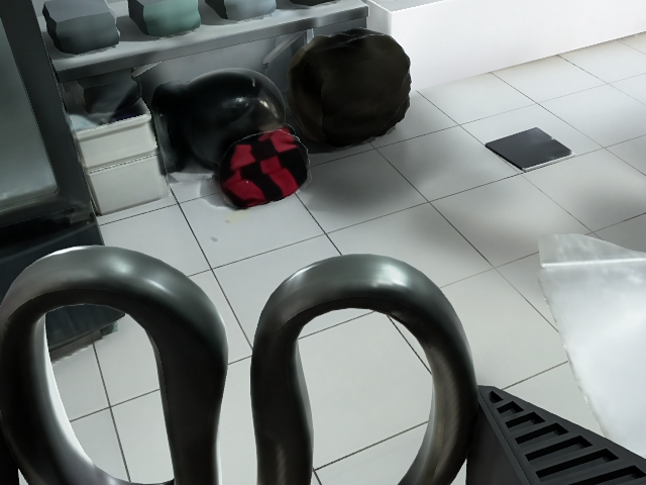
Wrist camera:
Laterally, the point at (617, 259) lies away from the gripper tips by 15.8 centimeters right.
For the fingertips to be even with the point at (642, 271), the arm must advance 18.4 centimeters.
To be in line with the point at (642, 271), the fingertips should slide 16.7 centimeters right.
Measured at the fingertips, my distance to the point at (626, 279) is 24.0 centimeters.
The range from the camera to the point at (617, 259) is 33.2 centimeters.
